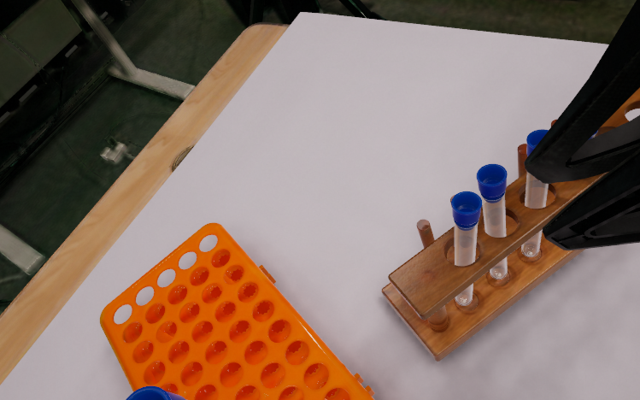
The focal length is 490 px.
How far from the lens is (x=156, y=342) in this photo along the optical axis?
366mm

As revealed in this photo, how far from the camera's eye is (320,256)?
0.42 meters

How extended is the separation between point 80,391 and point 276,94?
364 millimetres

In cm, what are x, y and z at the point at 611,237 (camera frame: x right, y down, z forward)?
(9.3, 1.2, 15.4)

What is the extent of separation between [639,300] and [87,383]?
438 mm

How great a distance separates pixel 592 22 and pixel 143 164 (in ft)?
4.08

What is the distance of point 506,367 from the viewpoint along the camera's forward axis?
321mm

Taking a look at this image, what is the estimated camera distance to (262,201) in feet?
1.58

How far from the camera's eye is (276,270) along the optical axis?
1.403 ft

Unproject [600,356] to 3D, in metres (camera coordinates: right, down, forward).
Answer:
(0.182, 0.102, 0.307)

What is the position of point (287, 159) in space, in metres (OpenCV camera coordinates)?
(-0.033, -0.041, 0.506)

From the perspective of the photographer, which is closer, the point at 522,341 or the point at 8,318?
the point at 522,341

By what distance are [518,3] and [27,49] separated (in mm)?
1511

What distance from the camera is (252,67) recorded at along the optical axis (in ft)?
2.15

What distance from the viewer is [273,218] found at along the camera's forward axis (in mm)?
465

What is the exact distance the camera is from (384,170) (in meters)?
0.46

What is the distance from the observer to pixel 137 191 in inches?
22.81

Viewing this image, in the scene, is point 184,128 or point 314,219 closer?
point 314,219

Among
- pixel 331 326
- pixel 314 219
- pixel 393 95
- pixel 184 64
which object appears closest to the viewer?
pixel 331 326

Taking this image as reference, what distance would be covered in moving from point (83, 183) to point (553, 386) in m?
1.61

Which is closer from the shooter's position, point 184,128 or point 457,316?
point 457,316

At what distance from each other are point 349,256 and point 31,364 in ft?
1.03

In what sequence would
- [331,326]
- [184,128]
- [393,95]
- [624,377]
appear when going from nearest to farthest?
1. [624,377]
2. [331,326]
3. [393,95]
4. [184,128]
